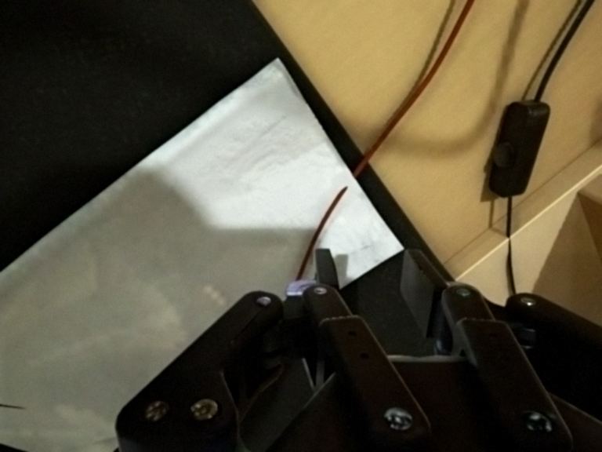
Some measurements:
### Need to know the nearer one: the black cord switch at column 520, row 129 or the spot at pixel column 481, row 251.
the black cord switch at column 520, row 129

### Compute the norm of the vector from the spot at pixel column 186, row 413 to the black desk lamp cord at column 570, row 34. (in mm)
approx. 253 mm

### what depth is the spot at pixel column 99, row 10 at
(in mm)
approx. 146 mm

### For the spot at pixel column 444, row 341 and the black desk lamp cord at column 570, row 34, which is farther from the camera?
the black desk lamp cord at column 570, row 34

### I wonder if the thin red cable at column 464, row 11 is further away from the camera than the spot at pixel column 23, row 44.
yes

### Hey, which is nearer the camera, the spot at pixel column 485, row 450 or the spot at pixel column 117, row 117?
the spot at pixel column 485, row 450

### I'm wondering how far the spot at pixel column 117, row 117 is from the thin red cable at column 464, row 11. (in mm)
approx. 166 mm

